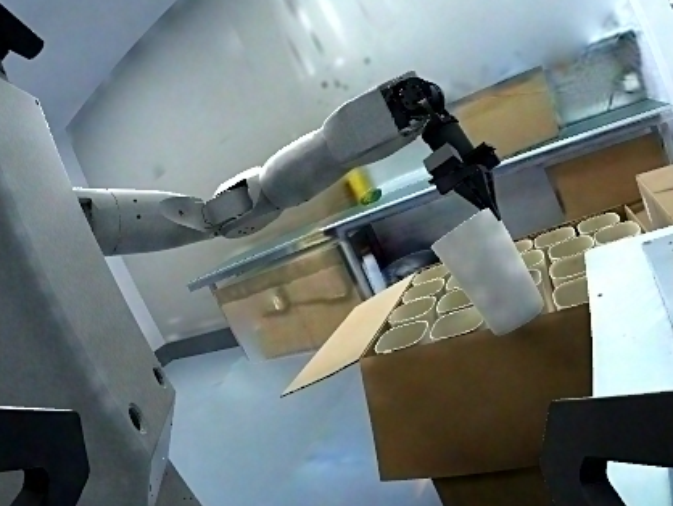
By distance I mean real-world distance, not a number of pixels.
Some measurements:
Calculate the distance from point [561, 424] to point [79, 360].
Just about 37.2 cm.
Please report how much more distance separates the camera from point [491, 484] than from point [561, 424].
77.4 cm more distance.
So how far away from us is point [451, 240] in this picture?
It's roughly 62.2 cm from the lens.
Can you measure point [451, 240] to point [491, 484]?
Close to 57.9 cm.
Say the depth of point [387, 316].
100.9 cm, roughly.
Where along the depth axis is point [79, 360], counting from the camera?
Approximately 33.3 cm.
